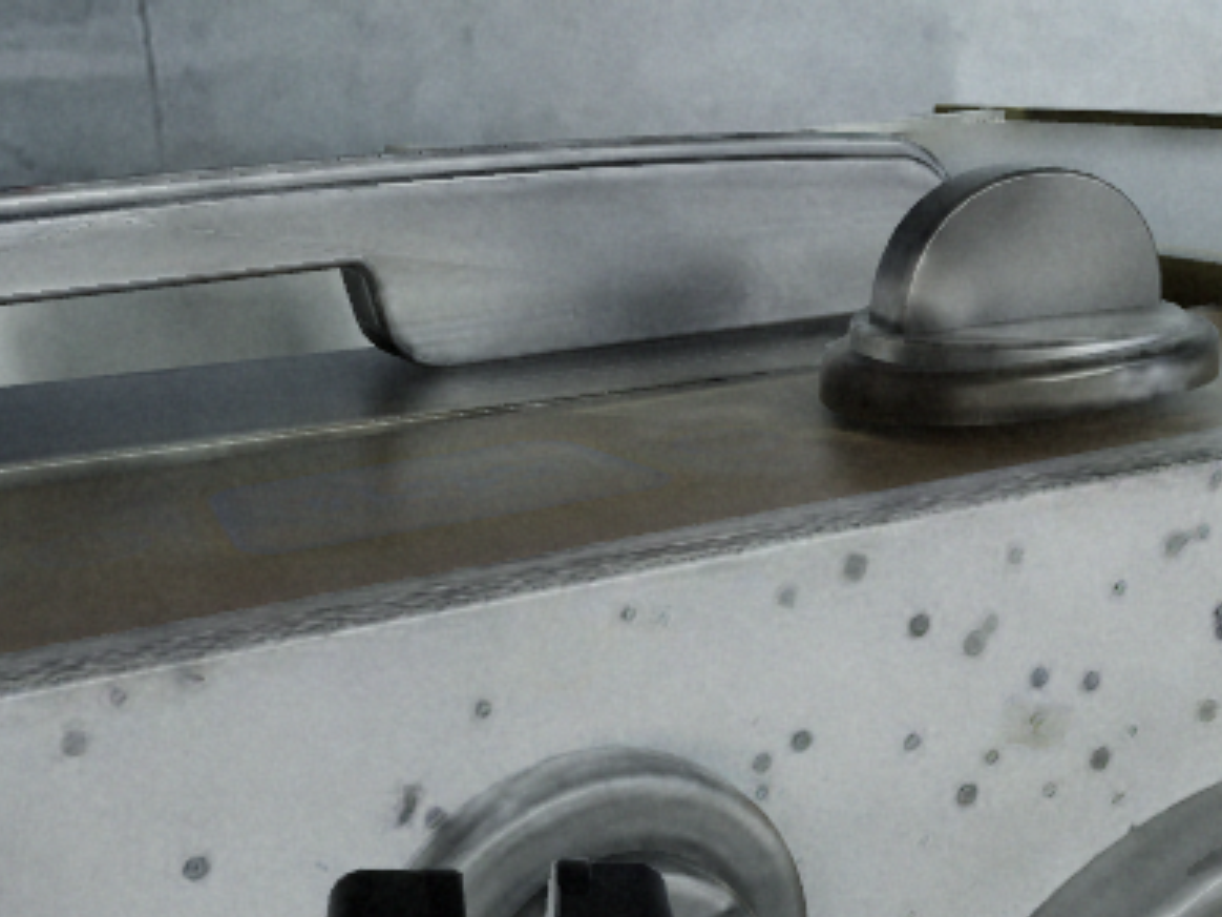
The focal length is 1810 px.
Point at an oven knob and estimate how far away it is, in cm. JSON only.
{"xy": [1059, 250], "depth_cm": 26.1}
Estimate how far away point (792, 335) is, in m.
0.344
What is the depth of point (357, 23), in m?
0.735
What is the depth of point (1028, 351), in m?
0.247
